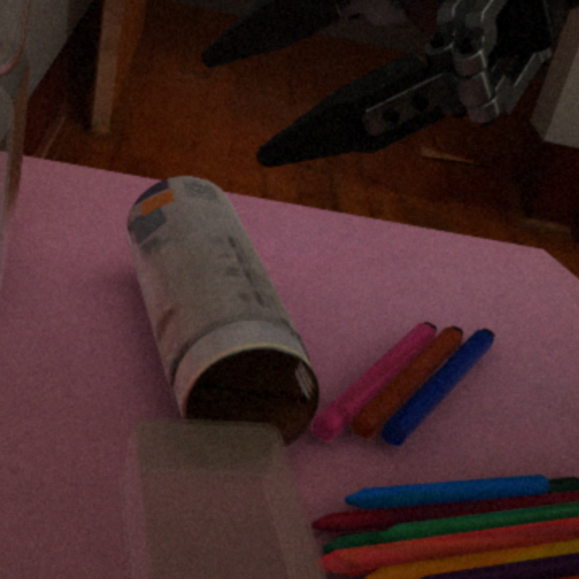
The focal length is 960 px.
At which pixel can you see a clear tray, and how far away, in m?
(195, 512), 0.344 m

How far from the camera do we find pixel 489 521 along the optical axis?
0.40 m

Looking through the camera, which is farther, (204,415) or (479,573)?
(204,415)

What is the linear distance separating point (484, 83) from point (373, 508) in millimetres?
184

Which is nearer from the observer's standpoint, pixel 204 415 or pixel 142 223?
pixel 204 415

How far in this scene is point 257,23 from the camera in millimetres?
398

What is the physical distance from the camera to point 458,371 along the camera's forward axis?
0.50 meters

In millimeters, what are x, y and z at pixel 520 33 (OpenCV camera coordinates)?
(77, -86, 326)

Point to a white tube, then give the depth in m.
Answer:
(205,297), 0.419 m

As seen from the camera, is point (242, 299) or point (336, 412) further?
point (336, 412)

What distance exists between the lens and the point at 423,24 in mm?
365

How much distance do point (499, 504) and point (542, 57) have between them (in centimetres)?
19.3

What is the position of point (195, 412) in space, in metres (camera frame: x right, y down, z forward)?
(-0.042, 0.055, 0.431)

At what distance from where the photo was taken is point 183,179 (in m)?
0.52

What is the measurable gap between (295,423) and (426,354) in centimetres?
11.5

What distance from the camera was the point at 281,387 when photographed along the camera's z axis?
444 mm

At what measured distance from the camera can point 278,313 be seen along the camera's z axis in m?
0.42

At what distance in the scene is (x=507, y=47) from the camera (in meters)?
0.33
